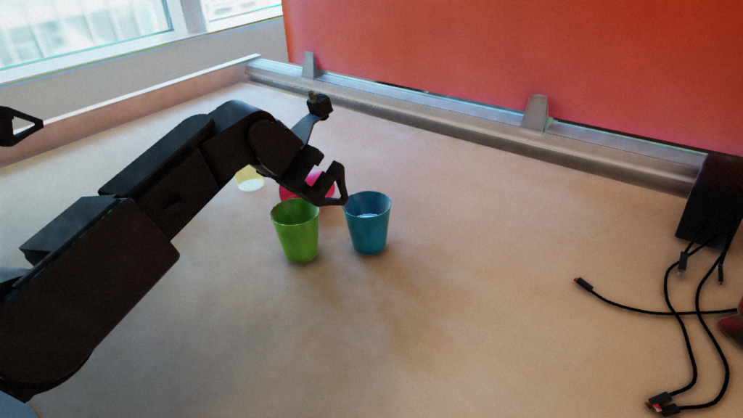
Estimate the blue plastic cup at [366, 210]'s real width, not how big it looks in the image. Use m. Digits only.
0.068

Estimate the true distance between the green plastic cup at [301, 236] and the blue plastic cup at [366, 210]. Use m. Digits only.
0.127

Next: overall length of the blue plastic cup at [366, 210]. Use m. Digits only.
0.104

